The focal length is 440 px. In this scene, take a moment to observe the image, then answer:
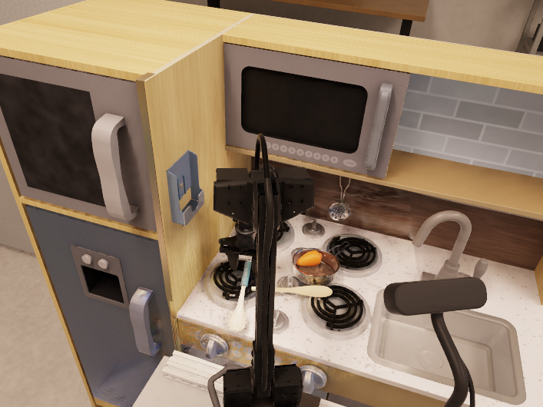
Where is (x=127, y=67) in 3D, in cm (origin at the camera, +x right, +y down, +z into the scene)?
(-19.1, -17.9, 59.1)

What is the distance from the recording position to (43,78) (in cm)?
63.4

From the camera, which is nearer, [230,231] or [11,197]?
[230,231]

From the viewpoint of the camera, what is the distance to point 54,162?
72.5 cm

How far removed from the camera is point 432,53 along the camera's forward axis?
28.18 inches

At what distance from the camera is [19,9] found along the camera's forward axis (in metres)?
1.13

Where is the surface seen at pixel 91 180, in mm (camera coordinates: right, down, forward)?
(-289, -38, 719)

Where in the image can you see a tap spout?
[419,236]

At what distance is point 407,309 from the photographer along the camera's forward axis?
14.54 inches

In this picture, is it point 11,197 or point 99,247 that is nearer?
point 99,247

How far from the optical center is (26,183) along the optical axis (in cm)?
78.0

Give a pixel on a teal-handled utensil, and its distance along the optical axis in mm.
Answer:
[236,316], 817 mm

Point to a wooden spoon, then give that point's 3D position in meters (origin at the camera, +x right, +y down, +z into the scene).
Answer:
[321,291], at (0.098, 0.172, 0.859)

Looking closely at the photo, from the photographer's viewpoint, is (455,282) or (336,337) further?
(336,337)

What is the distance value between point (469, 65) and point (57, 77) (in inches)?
23.92

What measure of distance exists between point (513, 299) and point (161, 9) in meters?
0.91

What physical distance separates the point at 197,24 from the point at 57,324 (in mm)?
1203

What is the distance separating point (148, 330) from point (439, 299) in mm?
634

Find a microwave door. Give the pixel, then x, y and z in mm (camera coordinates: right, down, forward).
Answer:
(308, 99), at (64, -179, 758)

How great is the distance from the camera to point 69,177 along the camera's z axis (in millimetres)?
732

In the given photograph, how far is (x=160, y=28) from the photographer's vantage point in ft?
2.44
